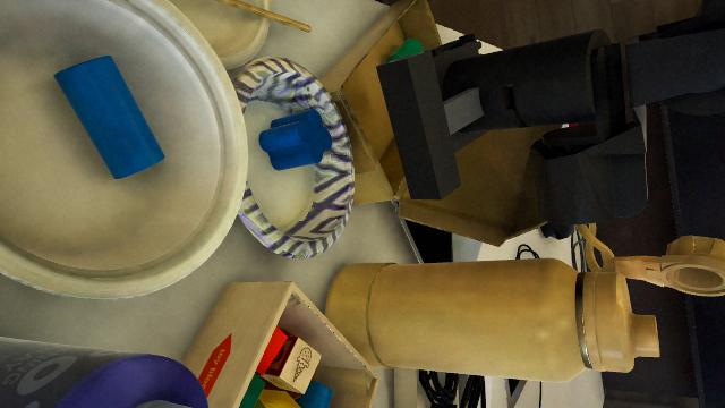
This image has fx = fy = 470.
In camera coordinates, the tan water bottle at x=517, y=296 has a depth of 33.0 centimeters.
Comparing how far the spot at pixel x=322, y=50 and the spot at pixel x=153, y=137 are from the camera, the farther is the spot at pixel x=322, y=50.
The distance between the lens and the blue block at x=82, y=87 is 23.3 centimeters.
